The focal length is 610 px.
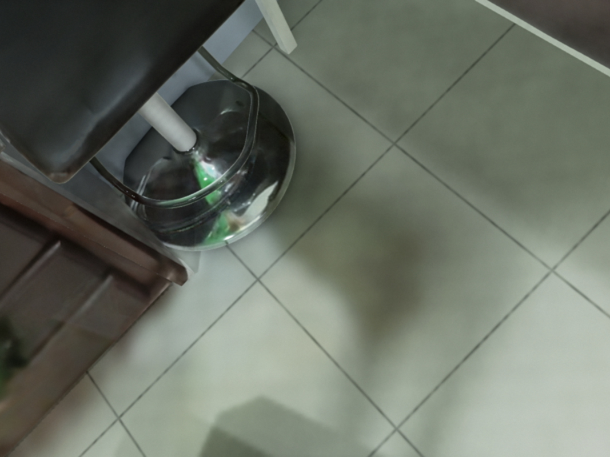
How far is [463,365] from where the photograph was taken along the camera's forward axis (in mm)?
1091

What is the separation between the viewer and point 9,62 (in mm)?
772

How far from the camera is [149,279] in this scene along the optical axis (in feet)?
3.950

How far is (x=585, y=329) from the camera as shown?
105.6 cm

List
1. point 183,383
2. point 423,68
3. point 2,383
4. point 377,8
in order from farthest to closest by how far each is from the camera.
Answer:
point 377,8, point 423,68, point 183,383, point 2,383

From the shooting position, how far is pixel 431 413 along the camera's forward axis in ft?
3.541

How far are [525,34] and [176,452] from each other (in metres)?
1.104

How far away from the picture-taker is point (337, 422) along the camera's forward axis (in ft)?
3.671

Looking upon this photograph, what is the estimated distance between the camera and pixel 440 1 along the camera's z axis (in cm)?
135.2

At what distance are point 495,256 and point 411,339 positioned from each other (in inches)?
8.66

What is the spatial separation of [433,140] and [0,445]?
1065 mm

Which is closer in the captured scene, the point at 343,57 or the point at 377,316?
the point at 377,316

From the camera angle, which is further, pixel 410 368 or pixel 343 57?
pixel 343 57

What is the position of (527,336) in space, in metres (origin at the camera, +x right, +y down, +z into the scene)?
(0.394, 0.192, 1.077)

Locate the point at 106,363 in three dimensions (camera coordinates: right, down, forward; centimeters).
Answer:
(-42.2, 28.5, 128.9)

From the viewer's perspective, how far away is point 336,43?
1392mm

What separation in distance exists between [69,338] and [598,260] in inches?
38.53

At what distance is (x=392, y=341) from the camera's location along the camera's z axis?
44.84 inches

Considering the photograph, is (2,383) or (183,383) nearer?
(2,383)

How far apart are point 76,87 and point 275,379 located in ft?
2.209

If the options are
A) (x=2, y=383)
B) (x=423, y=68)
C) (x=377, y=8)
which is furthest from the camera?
(x=377, y=8)

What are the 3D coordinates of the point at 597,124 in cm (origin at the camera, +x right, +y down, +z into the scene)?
(55.9, -19.9, 116.6)

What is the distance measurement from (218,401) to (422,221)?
0.534 meters
